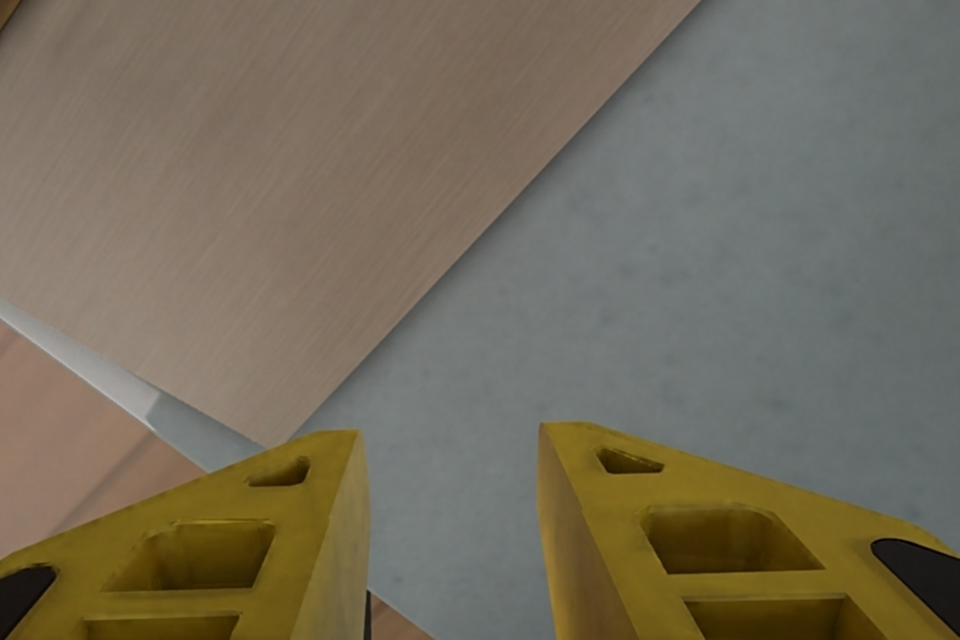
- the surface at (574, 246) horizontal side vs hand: Right
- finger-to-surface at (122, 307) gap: 15 centimetres
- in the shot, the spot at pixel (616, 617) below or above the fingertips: Below
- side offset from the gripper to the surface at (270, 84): 4 centimetres left
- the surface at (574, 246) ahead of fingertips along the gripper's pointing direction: 14 centimetres
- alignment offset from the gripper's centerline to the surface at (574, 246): 4 centimetres right, 6 centimetres down
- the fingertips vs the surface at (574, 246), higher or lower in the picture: Lower
